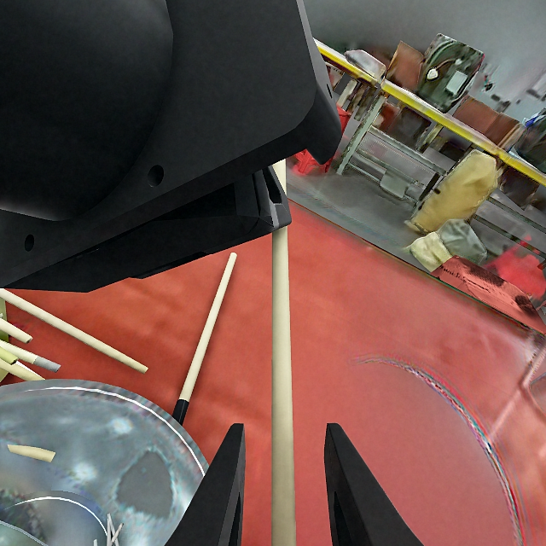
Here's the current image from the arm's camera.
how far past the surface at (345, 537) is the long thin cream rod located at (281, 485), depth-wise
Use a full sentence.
The depth of the long thin cream rod located at (281, 485) exceeds that of the surface at (345, 537) by 1.0 inches.
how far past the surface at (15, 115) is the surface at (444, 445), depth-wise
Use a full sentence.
The depth of the surface at (444, 445) exceeds that of the surface at (15, 115) by 10.6 inches.
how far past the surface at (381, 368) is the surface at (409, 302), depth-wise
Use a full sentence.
The depth of the surface at (409, 302) exceeds that of the surface at (381, 368) by 5.0 inches.
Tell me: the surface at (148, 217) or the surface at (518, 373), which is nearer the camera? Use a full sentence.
Of the two, the surface at (148, 217) and the surface at (518, 373), the one nearest the camera is the surface at (148, 217).
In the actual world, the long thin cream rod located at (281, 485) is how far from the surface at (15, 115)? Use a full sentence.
distance from the long thin cream rod located at (281, 485) to the surface at (15, 115) is roughly 4.3 inches
